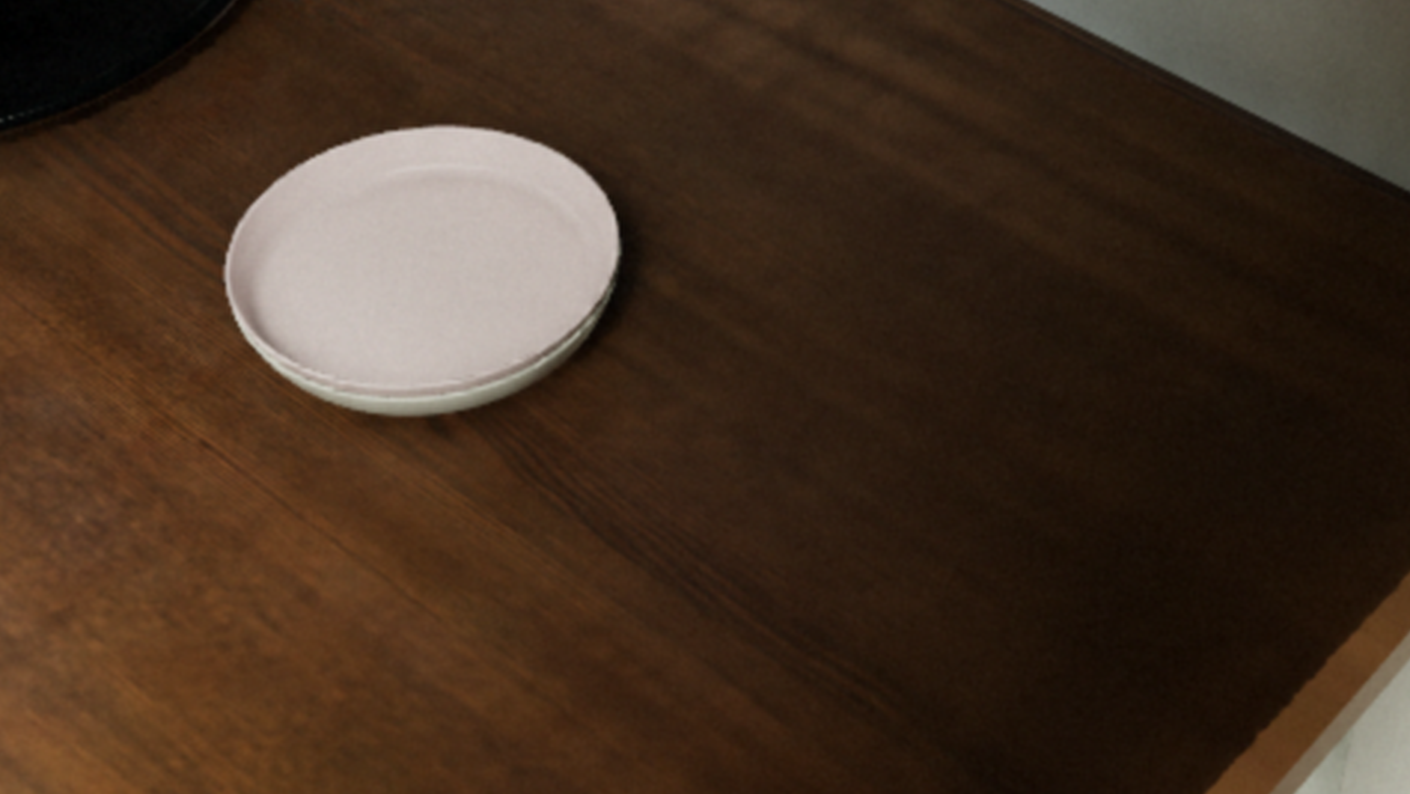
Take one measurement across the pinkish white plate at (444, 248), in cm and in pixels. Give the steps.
Real size ≈ 18.2 cm
Edge pixels: (226, 263), (615, 263)
Apparent size = 615 - 226 = 389 px
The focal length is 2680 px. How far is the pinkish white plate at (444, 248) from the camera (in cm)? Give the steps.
Depth = focal length · real size / apparent size = 2680 · 18.2 / 389 = 125.4 cm
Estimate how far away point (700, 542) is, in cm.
117.5
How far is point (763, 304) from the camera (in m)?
1.27
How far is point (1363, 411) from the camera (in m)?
1.22
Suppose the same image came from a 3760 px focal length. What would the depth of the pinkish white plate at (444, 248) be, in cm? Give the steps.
Depth = focal length · real size / apparent size = 3760 · 18.2 / 389 = 175.9 cm
